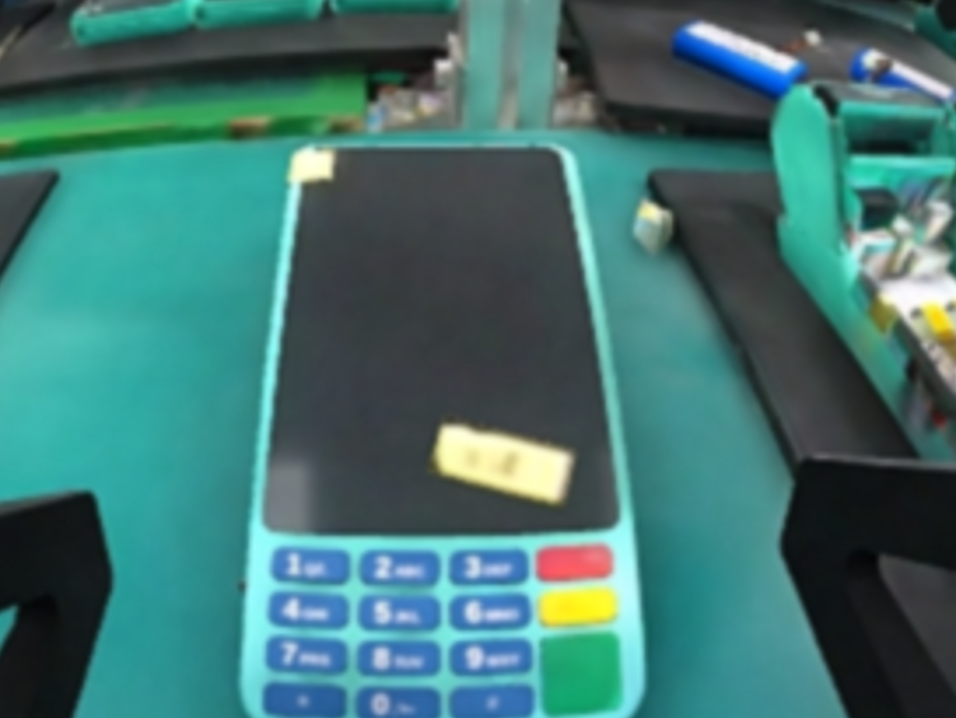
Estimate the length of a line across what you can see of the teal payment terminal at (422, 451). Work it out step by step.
True span ~ 7.3 cm
Opposite edges: (255, 451), (625, 451)
Span in pixels = 625 - 255 = 370 px
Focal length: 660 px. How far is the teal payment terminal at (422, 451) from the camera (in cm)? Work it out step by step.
Depth = focal length * true span / span in pixels = 660 * 7.3 / 370 = 13.0 cm
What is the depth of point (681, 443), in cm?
16.7
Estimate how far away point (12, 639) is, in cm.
5.6
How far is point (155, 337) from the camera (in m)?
0.200
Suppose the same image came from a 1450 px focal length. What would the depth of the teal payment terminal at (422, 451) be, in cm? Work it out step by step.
Depth = focal length * true span / span in pixels = 1450 * 7.3 / 370 = 28.6 cm
